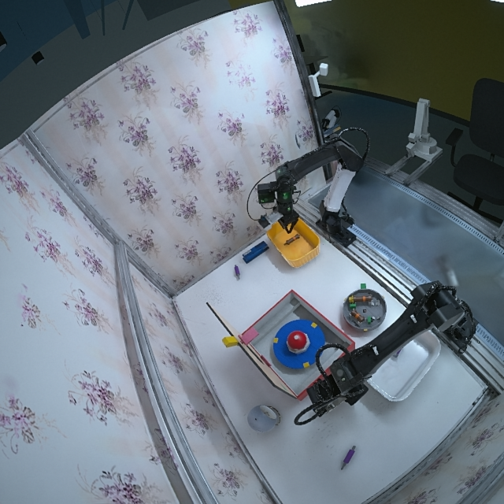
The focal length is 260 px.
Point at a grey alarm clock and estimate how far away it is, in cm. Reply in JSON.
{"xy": [262, 413], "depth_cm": 66.0}
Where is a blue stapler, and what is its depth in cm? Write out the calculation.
Location: (264, 246)
Opposite edges: (243, 260), (267, 244)
Size in the image = √((267 - 243)² + (260 - 244)²) = 29 px
Real size ≈ 12.9 cm
Distance from the camera = focal length · real size / size in the image = 260 · 12.9 / 29 = 115.7 cm
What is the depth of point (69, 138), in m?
0.668
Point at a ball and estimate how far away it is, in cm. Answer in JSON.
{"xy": [295, 340], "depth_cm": 77.7}
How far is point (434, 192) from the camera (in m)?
1.038
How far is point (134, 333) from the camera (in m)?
0.618
